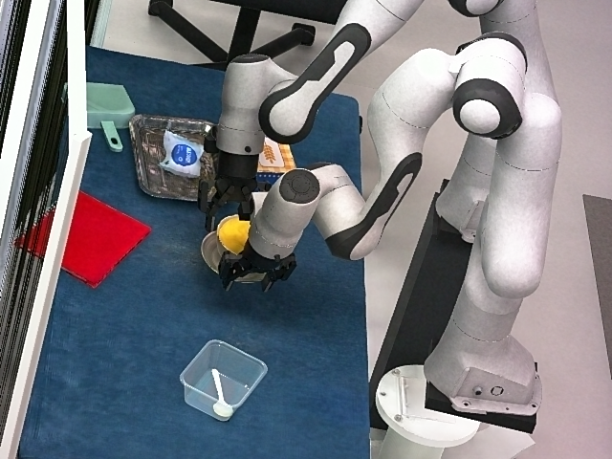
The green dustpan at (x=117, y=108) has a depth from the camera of 4.85 m.
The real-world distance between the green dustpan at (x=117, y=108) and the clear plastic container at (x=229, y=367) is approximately 0.74 m.
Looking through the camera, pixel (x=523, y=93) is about 4.08 m away.
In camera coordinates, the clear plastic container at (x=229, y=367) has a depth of 4.35 m.
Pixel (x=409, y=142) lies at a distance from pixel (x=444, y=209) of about 0.71 m.
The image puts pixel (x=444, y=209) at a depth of 4.83 m.
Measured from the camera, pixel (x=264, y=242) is 4.29 m away.
